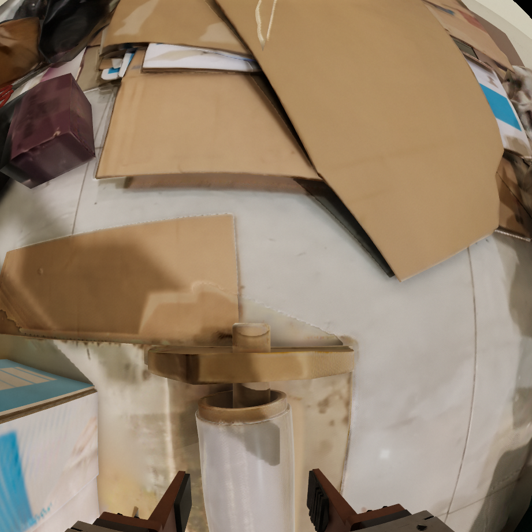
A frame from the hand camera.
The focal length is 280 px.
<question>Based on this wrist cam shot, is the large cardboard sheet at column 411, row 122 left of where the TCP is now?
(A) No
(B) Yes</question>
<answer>A</answer>
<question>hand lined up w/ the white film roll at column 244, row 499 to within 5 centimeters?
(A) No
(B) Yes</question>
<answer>B</answer>
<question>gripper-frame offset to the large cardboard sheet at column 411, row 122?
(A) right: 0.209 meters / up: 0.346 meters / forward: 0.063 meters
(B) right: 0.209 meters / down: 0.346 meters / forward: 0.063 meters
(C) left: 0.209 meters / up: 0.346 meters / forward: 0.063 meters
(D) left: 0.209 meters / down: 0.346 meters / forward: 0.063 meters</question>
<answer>A</answer>
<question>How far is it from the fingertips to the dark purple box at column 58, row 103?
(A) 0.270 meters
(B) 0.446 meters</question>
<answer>B</answer>
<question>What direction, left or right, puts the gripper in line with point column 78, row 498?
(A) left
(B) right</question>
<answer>A</answer>
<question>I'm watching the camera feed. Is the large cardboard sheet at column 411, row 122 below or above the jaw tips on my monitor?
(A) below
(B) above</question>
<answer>B</answer>
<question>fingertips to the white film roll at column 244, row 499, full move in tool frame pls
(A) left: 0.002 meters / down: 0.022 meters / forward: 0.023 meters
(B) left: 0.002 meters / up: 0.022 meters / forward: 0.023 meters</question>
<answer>A</answer>
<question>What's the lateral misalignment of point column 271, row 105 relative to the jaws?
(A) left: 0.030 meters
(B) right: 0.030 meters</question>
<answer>B</answer>
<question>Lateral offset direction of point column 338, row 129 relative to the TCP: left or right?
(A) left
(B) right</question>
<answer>B</answer>
